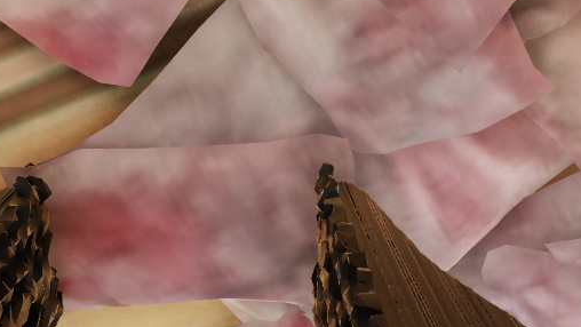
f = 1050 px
**Question:** Length of the straight line joining the surface at (336, 106) and the surface at (186, 105)? Report lengths in cm.
**Answer:** 1.8 centimetres

**Question:** How far is the surface at (554, 88) away from the surface at (245, 241)? Report lengths in cm.
**Answer:** 4.2 centimetres

**Question:** How far off is the surface at (254, 96) from the surface at (133, 286)? Report lengths in cm.
**Answer:** 2.9 centimetres

**Question:** Please report the distance between the lens and the surface at (333, 210). Report lengths in cm.
**Answer:** 11.4 centimetres

**Question:** Guess how far the surface at (254, 96) is from the lens. Report lengths in cm.
**Answer:** 12.5 centimetres

